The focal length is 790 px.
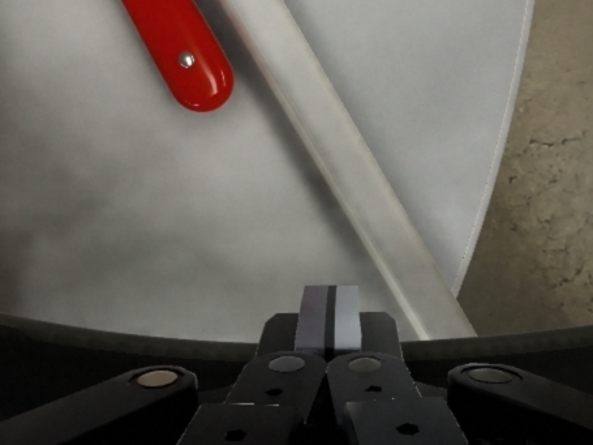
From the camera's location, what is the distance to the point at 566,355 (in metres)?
0.16

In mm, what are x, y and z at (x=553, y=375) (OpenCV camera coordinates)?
(53, 31, 159)

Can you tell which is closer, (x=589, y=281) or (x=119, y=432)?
(x=119, y=432)

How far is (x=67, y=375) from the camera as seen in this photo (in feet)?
0.62

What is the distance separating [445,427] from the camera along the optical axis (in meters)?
0.09

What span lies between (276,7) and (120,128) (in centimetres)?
6.6

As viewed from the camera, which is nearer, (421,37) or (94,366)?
(94,366)

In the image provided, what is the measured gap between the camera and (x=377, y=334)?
0.469ft

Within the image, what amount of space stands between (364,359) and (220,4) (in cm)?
14.1

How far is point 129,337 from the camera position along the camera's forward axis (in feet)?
0.62

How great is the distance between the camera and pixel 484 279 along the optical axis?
1014mm

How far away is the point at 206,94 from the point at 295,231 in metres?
0.05

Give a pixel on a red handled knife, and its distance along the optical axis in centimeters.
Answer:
(181, 34), 22.4 centimeters

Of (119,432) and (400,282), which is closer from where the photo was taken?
(119,432)

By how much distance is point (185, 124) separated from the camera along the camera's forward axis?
24.0 centimetres

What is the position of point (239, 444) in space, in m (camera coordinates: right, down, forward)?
(-0.006, 0.024, 0.088)

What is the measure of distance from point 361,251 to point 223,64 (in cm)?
7.0

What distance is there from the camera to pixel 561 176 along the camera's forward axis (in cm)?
97.8
